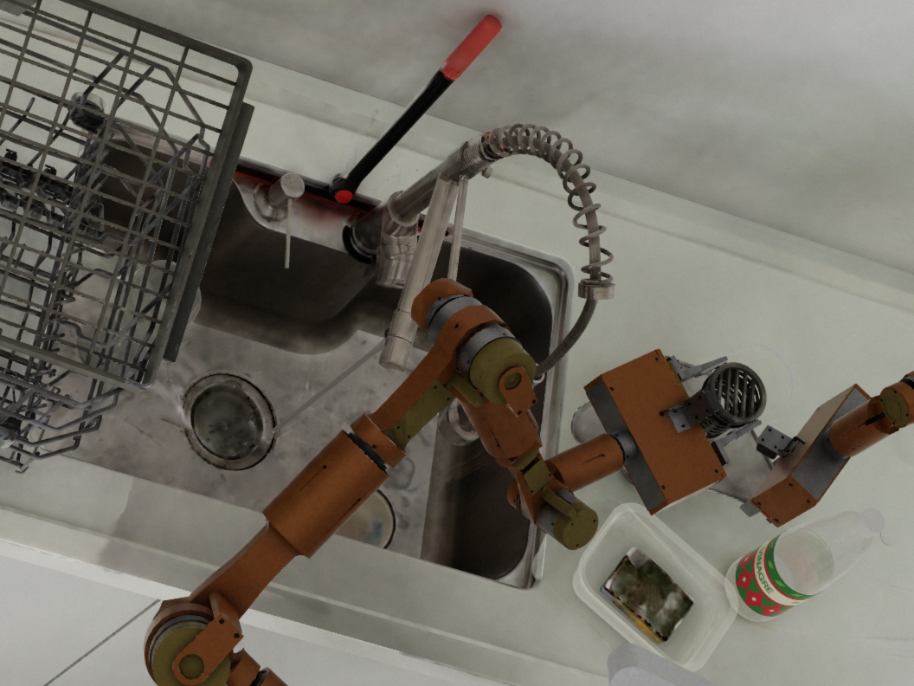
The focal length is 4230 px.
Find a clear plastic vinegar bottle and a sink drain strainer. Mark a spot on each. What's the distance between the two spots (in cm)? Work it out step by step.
Clear plastic vinegar bottle: at (842, 535), depth ~ 456.9 cm
Sink drain strainer: at (201, 404), depth ~ 484.8 cm
Difference in the image plane ~ 71.4 cm
Depth difference = 484.8 - 456.9 = 27.9 cm
Distance = sqrt(difference in the image plane**2 + depth difference**2) = sqrt(71.4**2 + 27.9**2) = 76.7 cm
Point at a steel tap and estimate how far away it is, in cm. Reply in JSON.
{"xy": [447, 184], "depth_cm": 454.1}
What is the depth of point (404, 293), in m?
4.49
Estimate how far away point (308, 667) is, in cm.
478.6
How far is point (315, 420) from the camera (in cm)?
488.4
